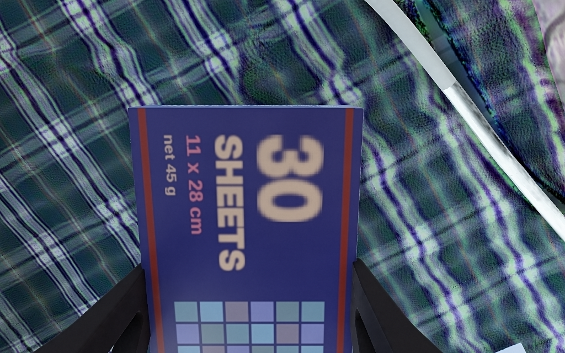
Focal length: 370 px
[INFO] the white cord near (518, 176) camera distance: 0.158 m.
[INFO] pixel (206, 274) z distance from camera: 0.114 m.
[INFO] extra camera distance pixel (146, 54) compared to pixel (238, 251): 0.042 m.
[INFO] larger camera distance pixel (401, 254) or pixel (304, 143): Pixel (401, 254).
[INFO] pixel (191, 196) range from camera: 0.108 m.
[INFO] pixel (346, 84) z-depth: 0.158 m.
[INFO] range pixel (238, 251) to the white cord near (518, 176): 0.126 m.
